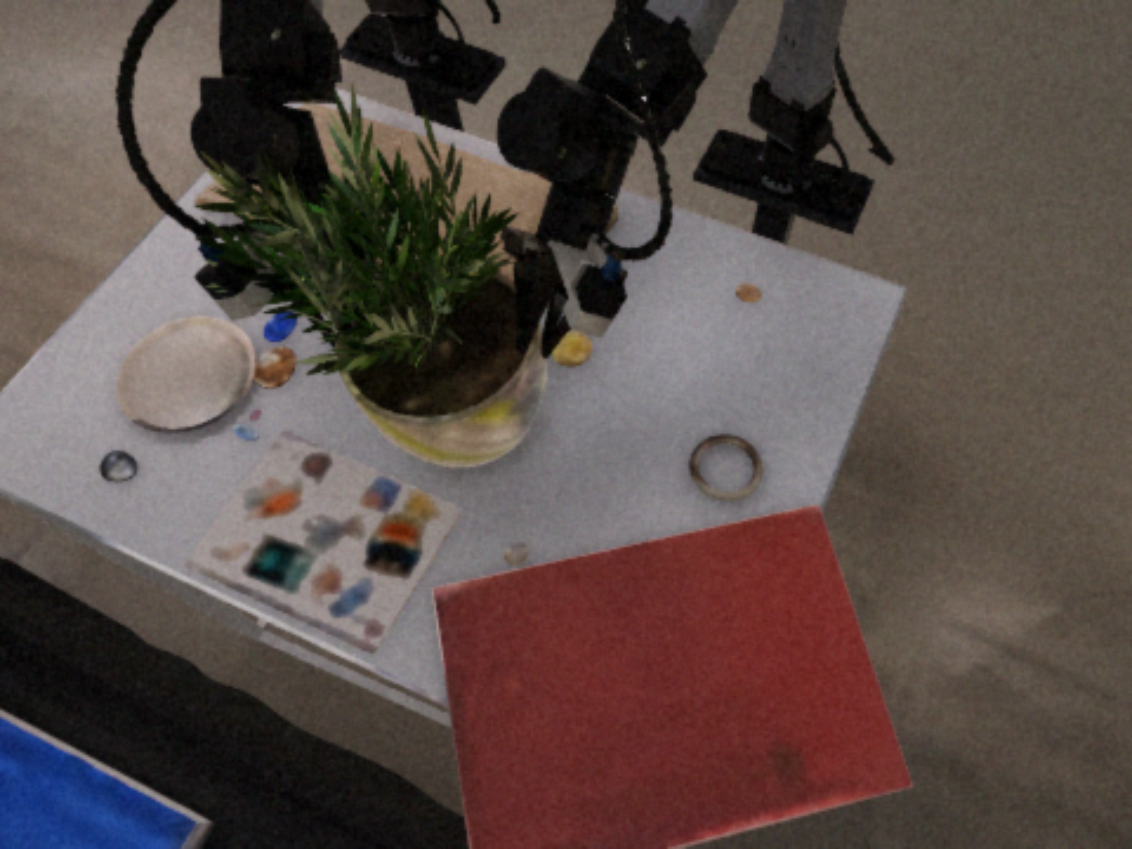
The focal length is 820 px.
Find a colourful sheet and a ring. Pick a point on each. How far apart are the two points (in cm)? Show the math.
Colourful sheet: at (350, 581), depth ~ 77.7 cm
Ring: at (696, 458), depth ~ 83.2 cm
Gap across the image ~ 35.0 cm
Depth gap = 83.2 - 77.7 = 5.5 cm
Total distance = sqrt(gap across the image**2 + depth gap**2) = sqrt(35.0**2 + 5.5**2) = 35.4 cm
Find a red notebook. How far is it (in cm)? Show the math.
Position in the image: (706, 729)
Opposite edges: (452, 740), (867, 650)
Span in pixels = sqrt((867 - 452)**2 + (740 - 650)**2) = 425 px
Real span ~ 37.4 cm
Distance = focal length * real span / span in pixels = 820 * 37.4 / 425 = 72.2 cm
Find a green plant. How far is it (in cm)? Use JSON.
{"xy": [463, 402], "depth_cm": 71.7}
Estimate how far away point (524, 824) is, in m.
0.68
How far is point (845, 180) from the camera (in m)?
0.98
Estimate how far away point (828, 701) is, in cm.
72.3
